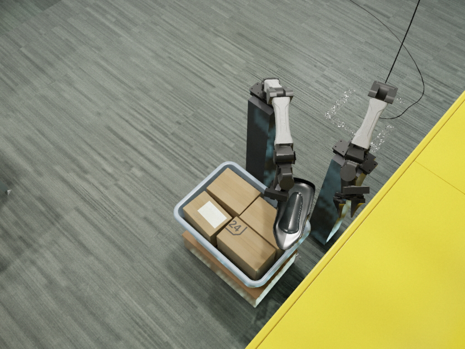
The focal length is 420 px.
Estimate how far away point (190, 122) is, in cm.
303.0
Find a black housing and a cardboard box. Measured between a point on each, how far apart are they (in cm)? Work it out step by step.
Black housing: at (304, 191), depth ≈ 183.4 cm
Cardboard box: at (237, 232), depth ≈ 203.9 cm
Gap across the image ≈ 35.2 cm
Depth gap = 203.9 - 183.4 = 20.5 cm
Straight-line distance = sqrt(gap across the image^2 + depth gap^2) = sqrt(35.2^2 + 20.5^2) = 40.7 cm
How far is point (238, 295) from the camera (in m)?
2.417
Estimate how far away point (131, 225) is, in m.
2.640
